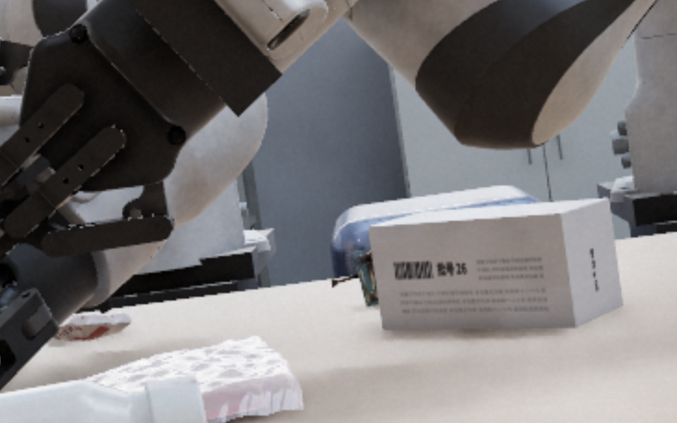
So how far away from us is the white box @ <464, 268> in this picture? roughly 75.1 centimetres
Check: the spot at pixel <225, 25> nearer than 76 centimetres to camera? Yes or no? yes
In this photo, does the spot at pixel <67, 41> lie less than 100 centimetres from the point the shot was taken from? Yes or no? yes
Could you estimate how far the spot at pixel <225, 154> is from the camera? roughly 80.0 centimetres
Estimate the camera's range to the spot at pixel <618, 138>. roughly 124.5 centimetres
Report the depth value at the spot at pixel <67, 64>. roughly 59.4 centimetres
Which is closest to the camera between the spot at pixel <128, 355> and the spot at pixel <199, 23>? the spot at pixel <199, 23>
